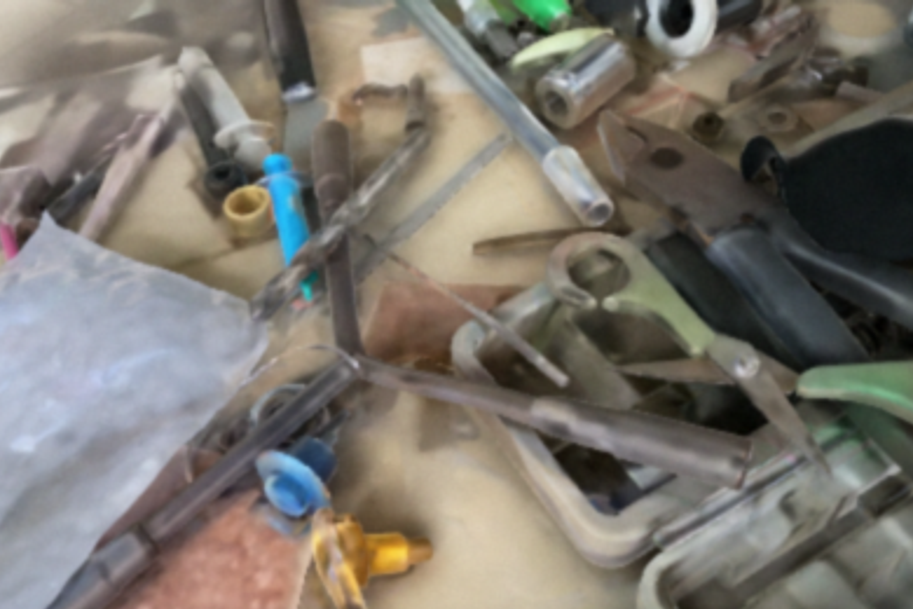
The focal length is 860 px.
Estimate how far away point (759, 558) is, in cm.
24.3
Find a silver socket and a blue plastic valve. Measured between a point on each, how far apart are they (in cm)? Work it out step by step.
Silver socket: pixel (581, 73), depth: about 36.6 cm
Blue plastic valve: pixel (289, 469), depth: about 27.2 cm
Gap in the image plane: about 19.2 cm
Depth gap = 36.6 - 27.2 = 9.4 cm
Total distance = sqrt(gap in the image plane^2 + depth gap^2) = sqrt(19.2^2 + 9.4^2) = 21.4 cm
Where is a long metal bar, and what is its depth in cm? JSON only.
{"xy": [588, 200], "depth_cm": 33.1}
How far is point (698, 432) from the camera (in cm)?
23.3
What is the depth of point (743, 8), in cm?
39.2
